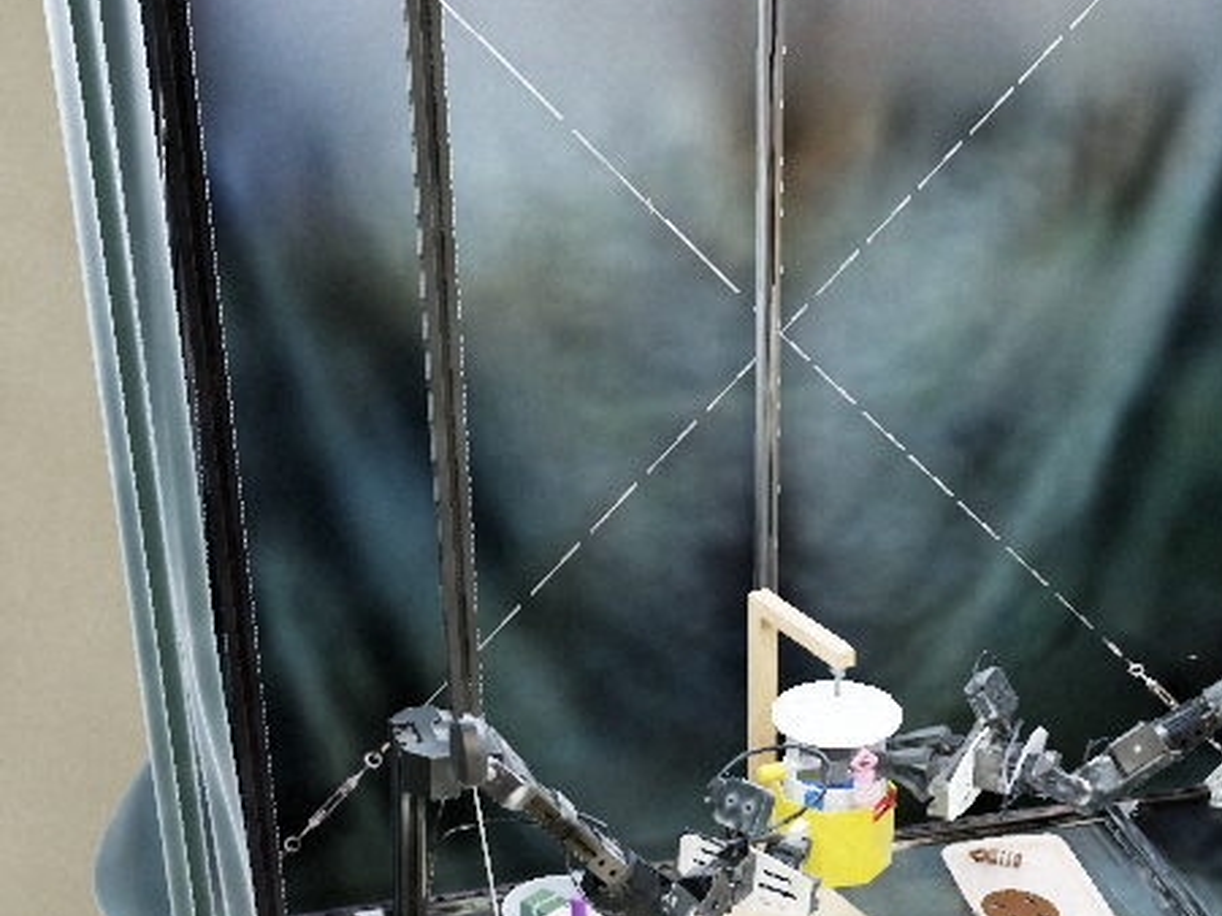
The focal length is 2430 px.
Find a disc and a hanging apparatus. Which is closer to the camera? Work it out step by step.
Disc: pixel (1012, 911), depth ~ 271.9 cm
Hanging apparatus: pixel (838, 730), depth ~ 244.4 cm
Depths: 244.4 < 271.9
Answer: hanging apparatus
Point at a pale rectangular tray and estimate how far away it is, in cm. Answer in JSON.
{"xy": [1044, 855], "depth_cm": 284.9}
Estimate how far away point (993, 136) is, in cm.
247.1
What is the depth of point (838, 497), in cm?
262.2
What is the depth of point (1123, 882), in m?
2.809
